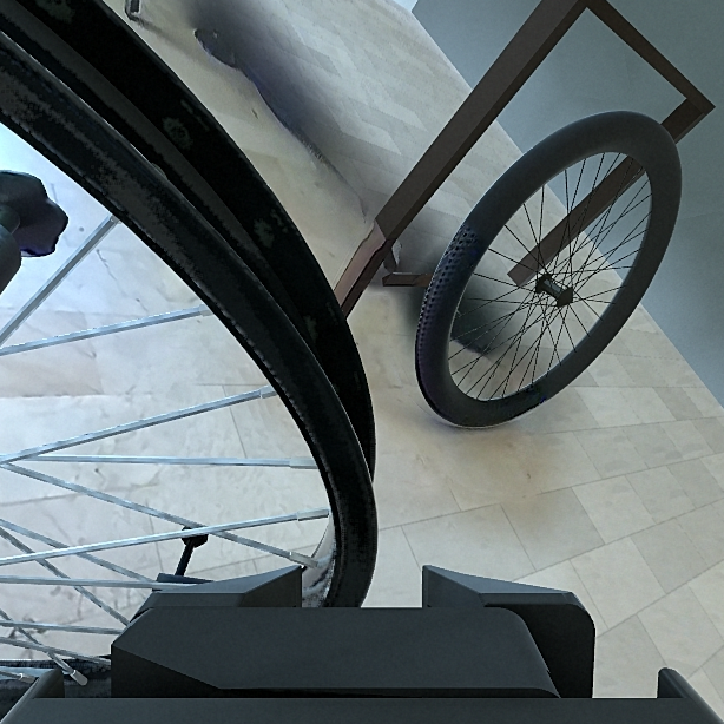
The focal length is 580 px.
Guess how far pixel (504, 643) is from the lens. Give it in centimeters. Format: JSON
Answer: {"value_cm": 9.2}
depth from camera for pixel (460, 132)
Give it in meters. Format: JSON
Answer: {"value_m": 1.341}
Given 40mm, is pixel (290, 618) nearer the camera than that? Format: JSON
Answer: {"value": false}
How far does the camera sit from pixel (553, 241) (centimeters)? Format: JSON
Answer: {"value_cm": 192.4}
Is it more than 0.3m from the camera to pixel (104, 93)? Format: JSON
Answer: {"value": false}
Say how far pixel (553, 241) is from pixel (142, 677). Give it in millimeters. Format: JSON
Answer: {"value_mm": 2002}
